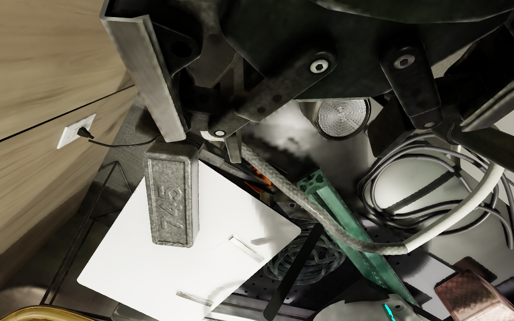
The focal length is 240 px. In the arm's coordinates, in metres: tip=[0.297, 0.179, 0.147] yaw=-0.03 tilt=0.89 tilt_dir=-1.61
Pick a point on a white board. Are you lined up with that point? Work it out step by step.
White board: pixel (225, 225)
Spot straight below the gripper: (282, 104)
Error right in the image: about -0.079 m
Error up in the image: about -0.140 m
Image right, in the arm's axes = (cos(yaw), sin(yaw)) = (cos(-0.03), sin(-0.03)) = (1.000, -0.030)
Image up, in the arm's axes = (-sin(yaw), cos(yaw)) = (0.030, 1.000)
Move = error right * image right + error up * image up = -0.079 * (1.000, -0.030) + (-0.140) * (0.030, 1.000) = (-0.083, -0.138) m
Goal = tip + move = (0.297, 0.179) + (-0.083, -0.138) = (0.214, 0.041) m
Length of the move = sqrt((-0.083)^2 + (-0.138)^2) = 0.161 m
Lined up (within 0.02 m)? 0.161 >= 0.02, so no
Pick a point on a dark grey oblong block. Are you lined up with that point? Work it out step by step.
Dark grey oblong block: pixel (166, 166)
Spot straight below the gripper: (282, 104)
Error right in the image: about -0.127 m
Error up in the image: about -0.039 m
Image right, in the arm's axes = (cos(yaw), sin(yaw)) = (cos(-0.03), sin(-0.03)) = (1.000, -0.030)
Image up, in the arm's axes = (-sin(yaw), cos(yaw)) = (0.030, 1.000)
Move = error right * image right + error up * image up = -0.127 * (1.000, -0.030) + (-0.039) * (0.030, 1.000) = (-0.128, -0.035) m
Goal = tip + move = (0.297, 0.179) + (-0.128, -0.035) = (0.169, 0.144) m
Length of the move = sqrt((-0.128)^2 + (-0.035)^2) = 0.133 m
Lined up (within 0.02 m)? 0.133 >= 0.02, so no
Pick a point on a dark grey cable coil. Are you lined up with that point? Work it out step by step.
Dark grey cable coil: pixel (379, 168)
Spot straight below the gripper: (282, 104)
Error right in the image: about 0.131 m
Error up in the image: about -0.089 m
Image right, in the arm's axes = (cos(yaw), sin(yaw)) = (cos(-0.03), sin(-0.03)) = (1.000, -0.030)
Image up, in the arm's axes = (-sin(yaw), cos(yaw)) = (0.030, 1.000)
Move = error right * image right + error up * image up = 0.131 * (1.000, -0.030) + (-0.089) * (0.030, 1.000) = (0.128, -0.093) m
Goal = tip + move = (0.297, 0.179) + (0.128, -0.093) = (0.425, 0.086) m
Length of the move = sqrt(0.128^2 + (-0.093)^2) = 0.158 m
Lined up (within 0.02 m)? 0.158 >= 0.02, so no
